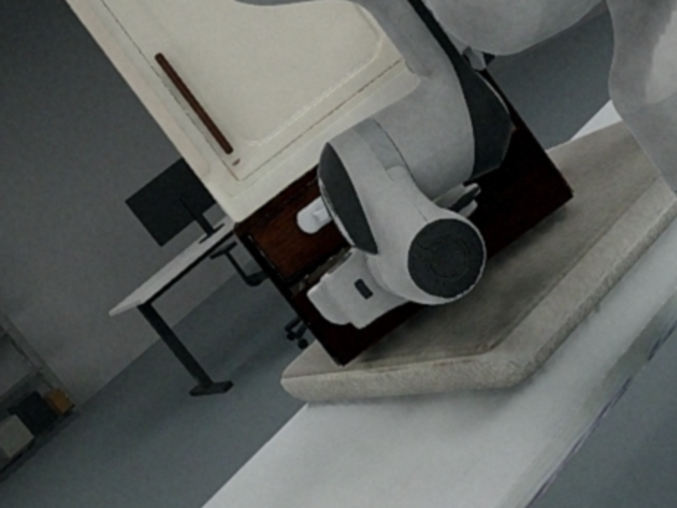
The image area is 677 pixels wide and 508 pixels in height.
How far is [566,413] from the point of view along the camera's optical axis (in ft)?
2.962

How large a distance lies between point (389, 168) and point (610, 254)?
0.950 ft

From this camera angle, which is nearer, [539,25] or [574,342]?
[539,25]

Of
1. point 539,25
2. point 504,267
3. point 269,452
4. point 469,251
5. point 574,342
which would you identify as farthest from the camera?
point 269,452

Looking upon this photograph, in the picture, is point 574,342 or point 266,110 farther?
point 266,110

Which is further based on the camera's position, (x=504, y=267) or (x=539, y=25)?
(x=504, y=267)

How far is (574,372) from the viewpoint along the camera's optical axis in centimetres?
96.3

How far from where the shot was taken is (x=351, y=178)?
2.988 feet

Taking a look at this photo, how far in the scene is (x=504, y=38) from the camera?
2.085 feet

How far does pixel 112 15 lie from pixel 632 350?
710mm

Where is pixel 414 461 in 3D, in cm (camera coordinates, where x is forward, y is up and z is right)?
(102.4, -20.2, 7.4)

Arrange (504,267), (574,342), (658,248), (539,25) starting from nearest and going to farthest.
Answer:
(539,25) < (574,342) < (658,248) < (504,267)

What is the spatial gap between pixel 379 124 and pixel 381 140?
0.018 m

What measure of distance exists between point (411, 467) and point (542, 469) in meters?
0.181

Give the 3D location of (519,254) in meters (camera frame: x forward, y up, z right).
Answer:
(1.185, -0.001, 0.203)

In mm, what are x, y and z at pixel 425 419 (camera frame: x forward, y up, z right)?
(1103, -173, 91)

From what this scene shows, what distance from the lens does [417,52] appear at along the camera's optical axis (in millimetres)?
923

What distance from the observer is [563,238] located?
113.0cm

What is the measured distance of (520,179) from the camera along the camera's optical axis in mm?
1178

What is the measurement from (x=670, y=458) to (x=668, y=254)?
1504 millimetres

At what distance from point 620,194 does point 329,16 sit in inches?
15.39

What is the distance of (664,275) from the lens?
1.021 metres

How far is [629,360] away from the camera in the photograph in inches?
36.75
